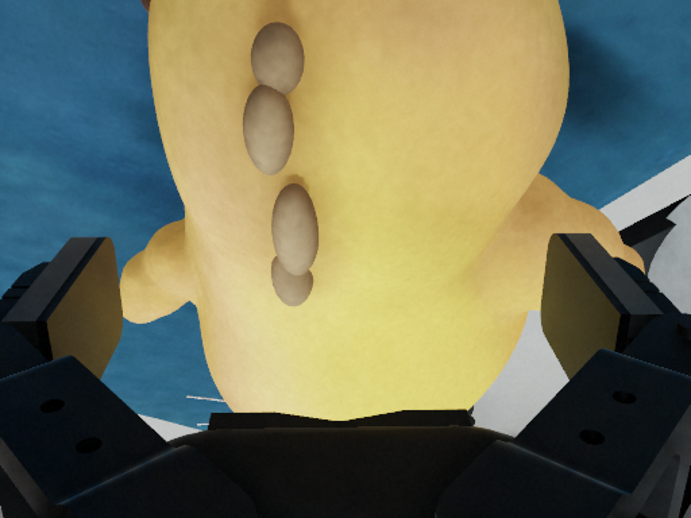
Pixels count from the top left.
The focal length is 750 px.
How far does point (186, 265) lie from the point of view of this shot?
1) 21.6 centimeters 2) 7.1 centimeters 3) 12.4 centimeters
1
How far does point (675, 223) lie from the point of view of this shot?
1) 15.0 centimeters 2) 29.6 centimeters
2
In three-dimensional space, how far apart are point (675, 223) and point (38, 433)?
1) 27.5 centimeters 2) 48.9 centimeters
1
How much more depth does point (388, 348) have than point (609, 352)?
1) 16.4 centimeters 2) 7.1 centimeters 3) 10.8 centimeters
3
